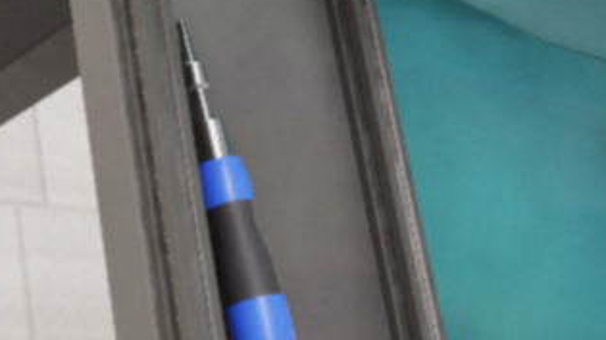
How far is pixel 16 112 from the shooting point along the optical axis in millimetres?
793

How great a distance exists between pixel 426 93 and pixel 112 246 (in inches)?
9.81

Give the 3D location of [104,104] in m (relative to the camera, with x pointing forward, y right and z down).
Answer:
(0.585, -0.089, -0.029)

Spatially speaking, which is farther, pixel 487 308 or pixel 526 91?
pixel 526 91

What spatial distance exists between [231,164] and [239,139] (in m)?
0.046

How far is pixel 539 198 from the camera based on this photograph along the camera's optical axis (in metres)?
0.800

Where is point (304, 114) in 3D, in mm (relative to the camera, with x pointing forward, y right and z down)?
(665, 1, -29)

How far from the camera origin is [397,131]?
0.682 metres

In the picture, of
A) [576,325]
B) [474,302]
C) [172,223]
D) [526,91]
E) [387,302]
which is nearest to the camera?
[172,223]

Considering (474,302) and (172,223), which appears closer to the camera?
(172,223)

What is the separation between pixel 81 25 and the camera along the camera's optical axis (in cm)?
60.3

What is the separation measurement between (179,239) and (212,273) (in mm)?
21

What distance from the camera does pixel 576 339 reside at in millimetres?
776

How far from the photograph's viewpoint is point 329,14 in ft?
2.312

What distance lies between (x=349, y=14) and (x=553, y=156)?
0.675 feet

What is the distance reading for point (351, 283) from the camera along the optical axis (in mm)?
646

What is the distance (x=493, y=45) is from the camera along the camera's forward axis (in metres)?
0.823
